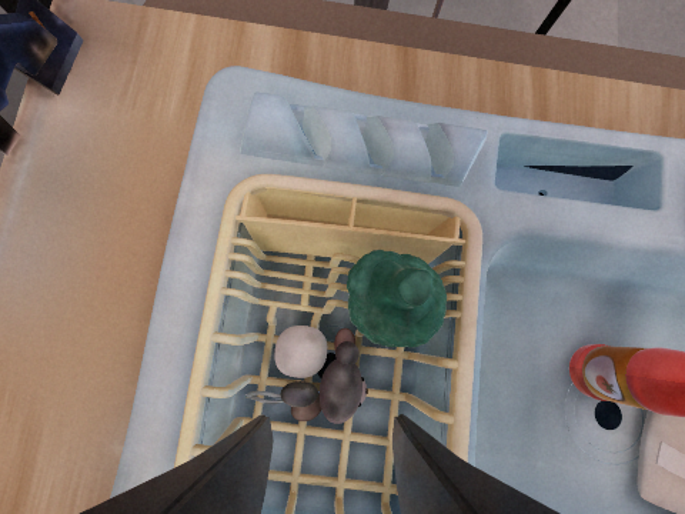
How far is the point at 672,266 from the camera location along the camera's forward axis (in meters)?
0.230

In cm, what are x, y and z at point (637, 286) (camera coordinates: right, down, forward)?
(19.3, 1.9, 26.1)

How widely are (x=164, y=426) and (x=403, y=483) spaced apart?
138mm

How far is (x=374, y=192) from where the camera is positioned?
0.665 feet

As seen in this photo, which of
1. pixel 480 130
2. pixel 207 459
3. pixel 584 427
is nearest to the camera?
pixel 207 459

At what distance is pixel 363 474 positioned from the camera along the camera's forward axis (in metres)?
0.236

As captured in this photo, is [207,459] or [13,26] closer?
[207,459]

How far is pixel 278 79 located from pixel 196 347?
5.83 inches

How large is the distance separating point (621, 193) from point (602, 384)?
0.391 feet

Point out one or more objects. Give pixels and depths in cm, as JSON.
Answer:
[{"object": "green toy broccoli", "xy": [410, 319], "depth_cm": 18.1}, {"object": "yellow dish rack", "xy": [346, 237], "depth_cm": 20.9}]

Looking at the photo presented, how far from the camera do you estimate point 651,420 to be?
0.241m

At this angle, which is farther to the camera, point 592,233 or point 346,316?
point 346,316

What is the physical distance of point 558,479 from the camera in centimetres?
24.2

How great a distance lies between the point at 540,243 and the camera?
0.732 feet

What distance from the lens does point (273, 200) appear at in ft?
0.716

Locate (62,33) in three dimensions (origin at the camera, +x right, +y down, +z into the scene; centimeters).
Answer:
(-21.1, -16.8, 30.2)

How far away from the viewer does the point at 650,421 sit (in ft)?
0.793

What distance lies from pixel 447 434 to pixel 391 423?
5.1cm
